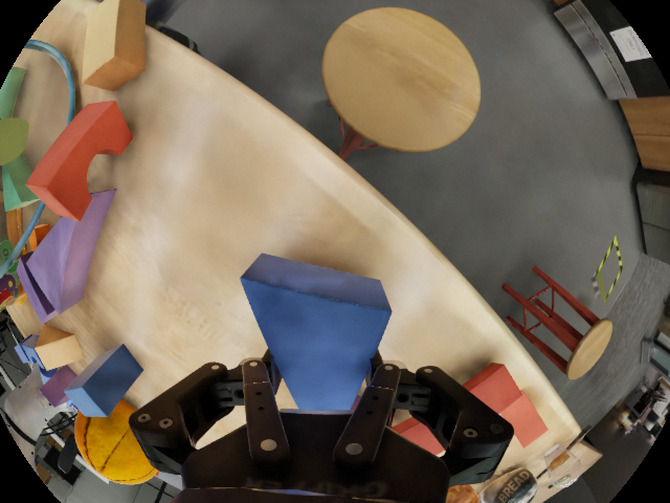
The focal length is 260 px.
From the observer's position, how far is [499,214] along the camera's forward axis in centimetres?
115.9

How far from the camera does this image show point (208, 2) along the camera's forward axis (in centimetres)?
79.5

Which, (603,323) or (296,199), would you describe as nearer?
(296,199)

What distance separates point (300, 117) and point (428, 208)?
0.725m

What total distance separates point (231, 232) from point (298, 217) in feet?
0.152

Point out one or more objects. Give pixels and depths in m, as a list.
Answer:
- stool [599,330]: 0.643 m
- blue rectangular block [119,375]: 0.167 m
- purple wedge [65,271]: 0.129 m
- orange block [126,50]: 0.094 m
- blue wedge block [292,316]: 0.119 m

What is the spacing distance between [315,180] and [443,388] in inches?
5.12

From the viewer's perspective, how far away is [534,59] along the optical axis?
2.843 ft

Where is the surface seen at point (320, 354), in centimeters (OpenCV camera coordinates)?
(-0.7, 5.4, 12.6)

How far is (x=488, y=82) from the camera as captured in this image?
3.110 feet

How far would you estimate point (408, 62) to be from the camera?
0.392 metres

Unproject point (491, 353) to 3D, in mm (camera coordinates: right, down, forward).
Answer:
(146, 95, 195)

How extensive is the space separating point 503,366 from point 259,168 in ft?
0.779

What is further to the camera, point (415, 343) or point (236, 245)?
point (415, 343)

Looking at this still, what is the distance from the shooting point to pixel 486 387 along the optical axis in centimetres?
16.5

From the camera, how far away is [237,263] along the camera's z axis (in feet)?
0.545

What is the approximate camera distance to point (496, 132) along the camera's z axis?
1.030 meters

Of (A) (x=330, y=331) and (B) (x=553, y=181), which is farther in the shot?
(B) (x=553, y=181)
